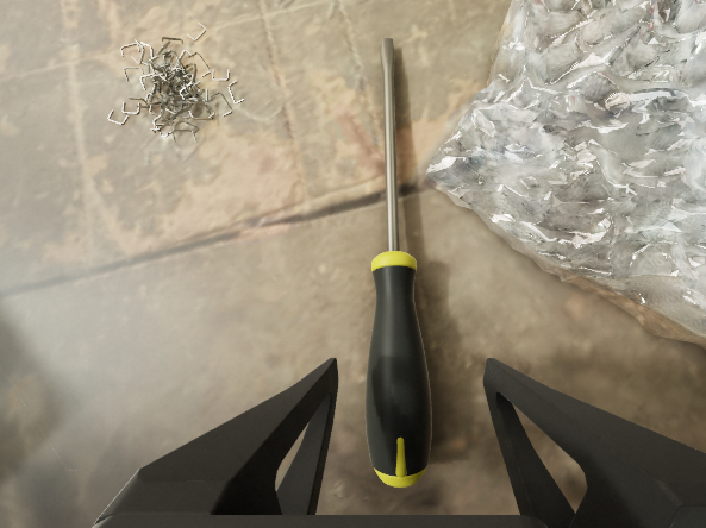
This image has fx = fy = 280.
Operator: Guess how far the spot at (429, 180) is from the lens. Tell me briefly.
Robot: The spot at (429, 180) is at a depth of 175 mm.
Operator: Guess how far the spot at (322, 453) is from the lens. Tell me briefly.
Robot: The spot at (322, 453) is at a depth of 94 mm.
Operator: Guess how far the spot at (662, 313) is from the lens. Tell me briefly.
Robot: The spot at (662, 313) is at a depth of 122 mm.
Operator: Guess how far the spot at (280, 496) is from the lens. Tell me briefly.
Robot: The spot at (280, 496) is at a depth of 85 mm.
Operator: Guess how far the spot at (474, 126) is from the lens. Tell me briefly.
Robot: The spot at (474, 126) is at a depth of 157 mm.
